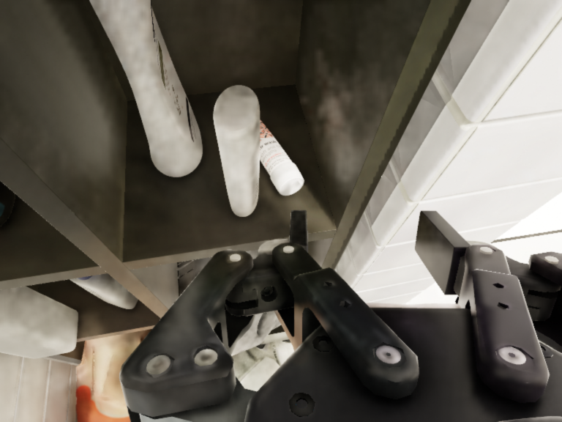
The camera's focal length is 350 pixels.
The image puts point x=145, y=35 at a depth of 0.22 m.
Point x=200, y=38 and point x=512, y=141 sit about 0.29 m from each other.
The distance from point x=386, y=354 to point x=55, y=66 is 0.26 m.
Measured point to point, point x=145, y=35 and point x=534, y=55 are 0.20 m apart.
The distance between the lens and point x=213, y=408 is 0.08 m.
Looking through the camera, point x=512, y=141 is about 0.19 m away.
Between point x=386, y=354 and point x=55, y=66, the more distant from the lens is point x=55, y=66.
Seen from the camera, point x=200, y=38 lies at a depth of 0.35 m.
